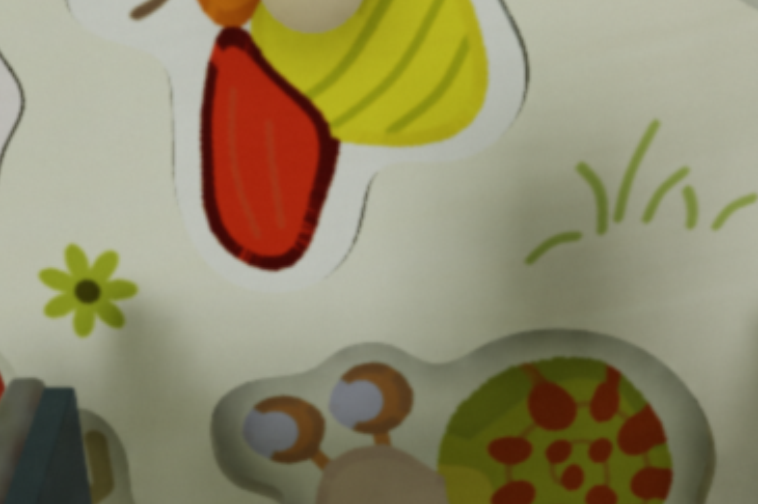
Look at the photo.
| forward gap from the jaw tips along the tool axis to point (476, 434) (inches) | 1.2 |
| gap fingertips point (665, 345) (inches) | 1.8 |
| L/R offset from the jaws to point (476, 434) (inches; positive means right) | 0.3 |
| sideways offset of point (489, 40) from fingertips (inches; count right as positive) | 0.3 |
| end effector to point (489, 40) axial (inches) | 1.5 |
